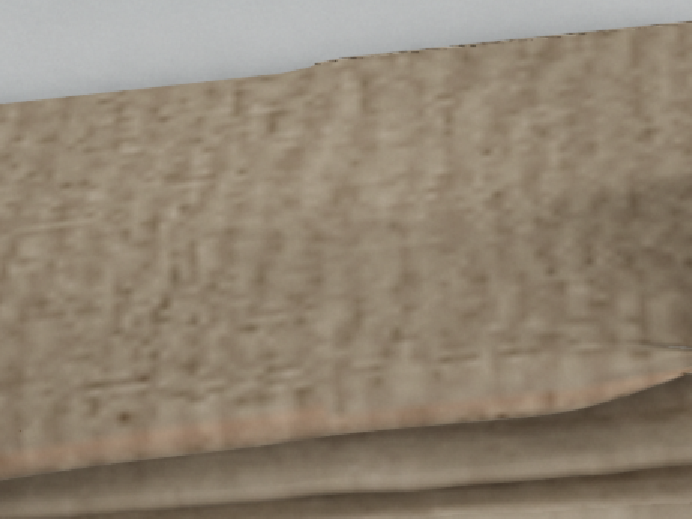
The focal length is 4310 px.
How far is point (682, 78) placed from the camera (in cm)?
69.3

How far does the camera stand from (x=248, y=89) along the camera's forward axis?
711 mm

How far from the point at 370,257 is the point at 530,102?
3.9 cm

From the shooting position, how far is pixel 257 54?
736mm

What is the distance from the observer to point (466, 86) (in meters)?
0.700

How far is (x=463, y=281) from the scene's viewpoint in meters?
0.674

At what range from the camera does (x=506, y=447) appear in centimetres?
67.1

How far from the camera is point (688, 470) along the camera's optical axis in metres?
0.671

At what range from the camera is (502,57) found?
703mm

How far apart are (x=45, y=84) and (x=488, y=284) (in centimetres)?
10.6

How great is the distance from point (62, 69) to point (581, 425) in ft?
0.410

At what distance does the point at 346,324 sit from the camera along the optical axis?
67.3 cm

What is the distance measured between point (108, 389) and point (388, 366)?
0.145 ft

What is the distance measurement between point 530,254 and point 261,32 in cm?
8.6

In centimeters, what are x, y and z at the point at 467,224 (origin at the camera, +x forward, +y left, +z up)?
(68.0, -1.9, 0.6)

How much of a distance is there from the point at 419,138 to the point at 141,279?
0.051 metres

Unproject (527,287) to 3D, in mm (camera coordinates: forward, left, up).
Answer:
(670, -28, -4)

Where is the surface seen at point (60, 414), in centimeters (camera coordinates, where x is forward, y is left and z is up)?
(67.1, 4.4, -2.4)
